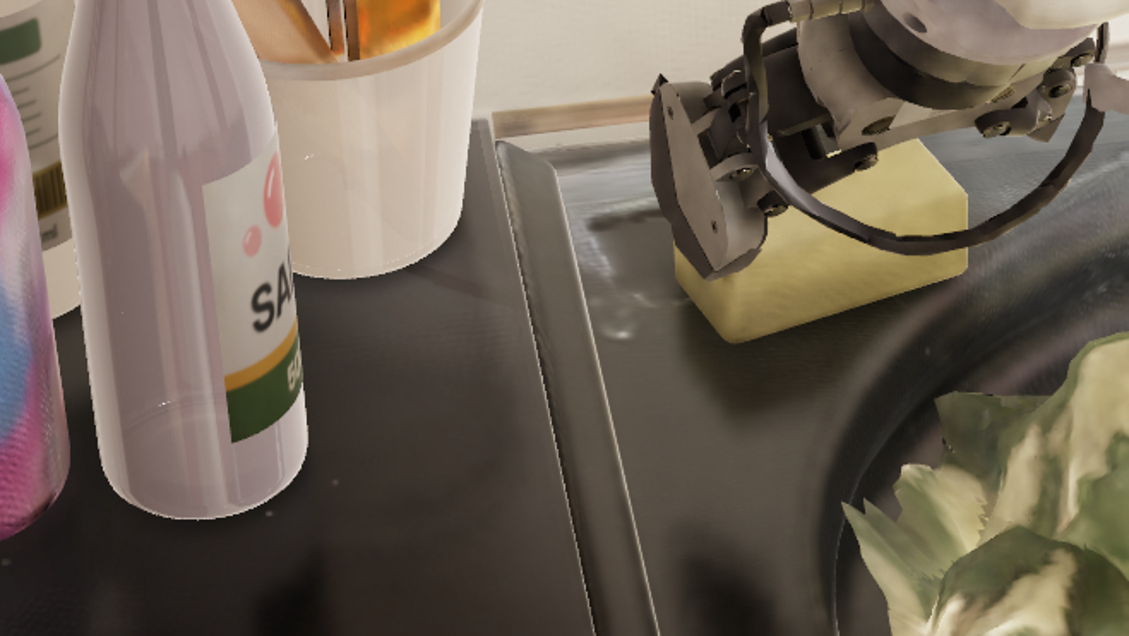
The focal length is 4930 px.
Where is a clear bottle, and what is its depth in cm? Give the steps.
Position in the image: (220, 239)
Opposite edges: (75, 257), (287, 235)
Apparent size = sqrt((287 - 75)^2 + (257 - 235)^2) = 213 px
Physical size ≈ 6.4 cm
Depth = focal length * physical size / apparent size = 4930 * 6.4 / 213 = 148.1 cm
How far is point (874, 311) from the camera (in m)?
1.633
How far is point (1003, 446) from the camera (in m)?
1.557
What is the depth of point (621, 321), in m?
1.637
